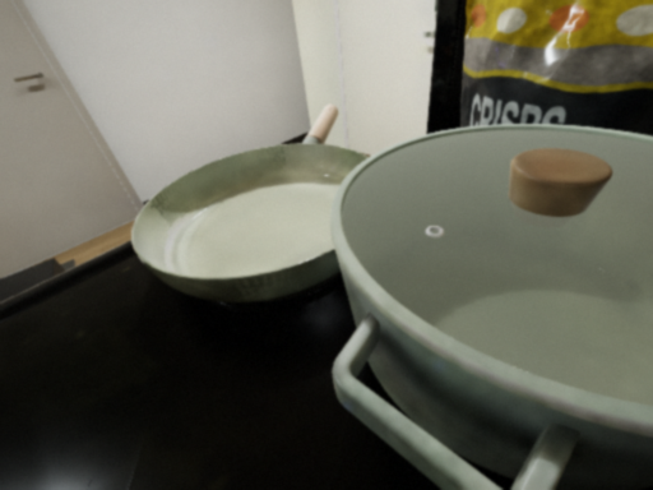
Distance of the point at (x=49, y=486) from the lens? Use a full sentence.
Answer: The point at (x=49, y=486) has a depth from the camera of 20.3 centimeters.
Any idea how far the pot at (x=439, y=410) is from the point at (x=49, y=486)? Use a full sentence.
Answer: The distance from the pot at (x=439, y=410) to the point at (x=49, y=486) is 25.9 centimeters.
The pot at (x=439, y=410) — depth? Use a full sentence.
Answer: The distance between the lens and the pot at (x=439, y=410) is 14.4 centimeters.
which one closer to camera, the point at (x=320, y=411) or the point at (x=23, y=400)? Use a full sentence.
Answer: Of the point at (x=320, y=411) and the point at (x=23, y=400), the camera is closer to the point at (x=320, y=411).
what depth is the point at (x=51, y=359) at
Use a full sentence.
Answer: The distance from the camera to the point at (x=51, y=359) is 28.4 centimeters.
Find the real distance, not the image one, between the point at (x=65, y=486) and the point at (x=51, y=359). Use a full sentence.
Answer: Between the point at (x=65, y=486) and the point at (x=51, y=359), the distance is 12.9 centimeters.
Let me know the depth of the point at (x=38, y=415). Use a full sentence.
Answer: The point at (x=38, y=415) appears at a camera distance of 24.3 centimeters.
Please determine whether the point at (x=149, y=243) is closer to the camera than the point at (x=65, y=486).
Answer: No.
